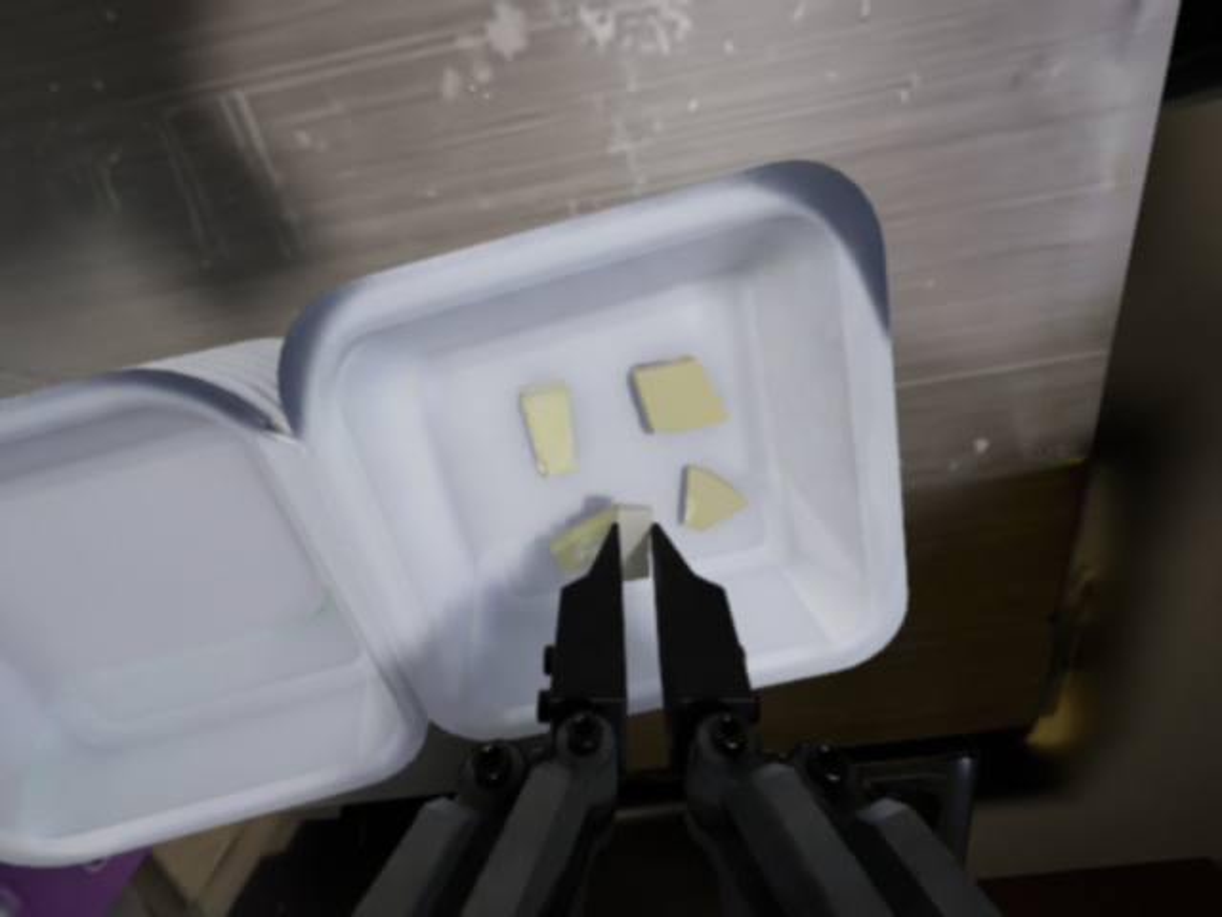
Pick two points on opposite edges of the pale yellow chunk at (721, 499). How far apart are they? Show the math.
Actual span ≈ 2.3 cm
Endpoints: (685, 496), (746, 502)
Span in pixels = √((746 - 685)² + (502 - 496)²) = 61 px
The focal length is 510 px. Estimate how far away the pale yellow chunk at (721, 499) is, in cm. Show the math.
Depth = focal length · actual span / span in pixels = 510 · 2.3 / 61 = 19.2 cm
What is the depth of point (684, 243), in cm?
12.8
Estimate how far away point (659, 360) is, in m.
0.171
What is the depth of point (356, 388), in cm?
13.6
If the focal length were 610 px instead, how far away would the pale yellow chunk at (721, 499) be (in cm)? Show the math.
Depth = focal length · actual span / span in pixels = 610 · 2.3 / 61 = 23.0 cm
